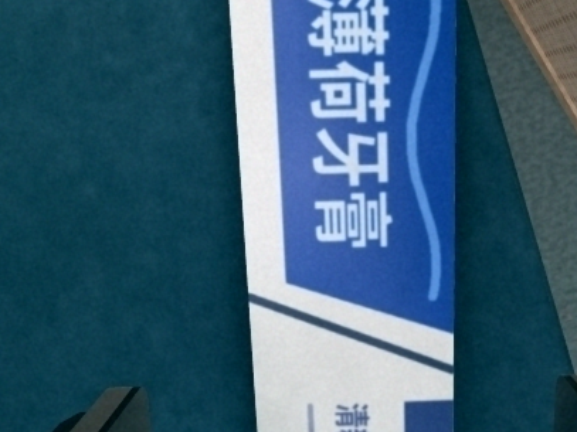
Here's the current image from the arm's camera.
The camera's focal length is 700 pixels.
Prompt: Looking at this photo, what's the depth of the spot at pixel [529, 312]?
Response: 24.3 cm.

Prompt: If you measured from the camera, would the spot at pixel [160, 194] or the spot at pixel [567, 224] be closer?
Response: The spot at pixel [160, 194].

Prompt: What's the range from the camera to the spot at pixel [301, 344]?
Response: 22.0 cm.

Prompt: How far does the spot at pixel [460, 275] lie from the point of view of this shot?
Response: 24.3 cm.

